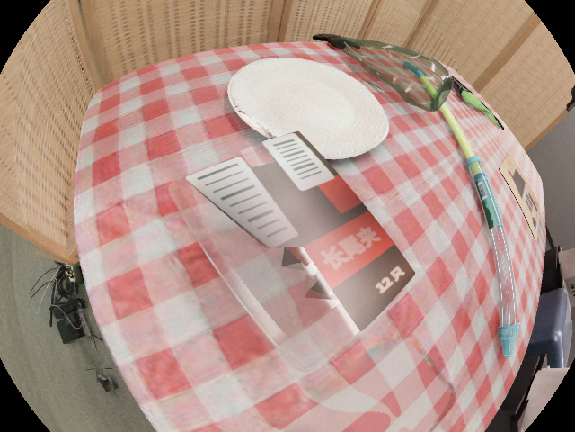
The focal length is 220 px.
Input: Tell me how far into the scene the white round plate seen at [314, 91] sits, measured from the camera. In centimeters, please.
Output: ~26.1 cm
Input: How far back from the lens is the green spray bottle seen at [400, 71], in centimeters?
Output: ~26.4 cm
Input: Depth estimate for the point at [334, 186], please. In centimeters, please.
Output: ~11.1 cm
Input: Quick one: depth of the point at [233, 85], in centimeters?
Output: ~21.9 cm
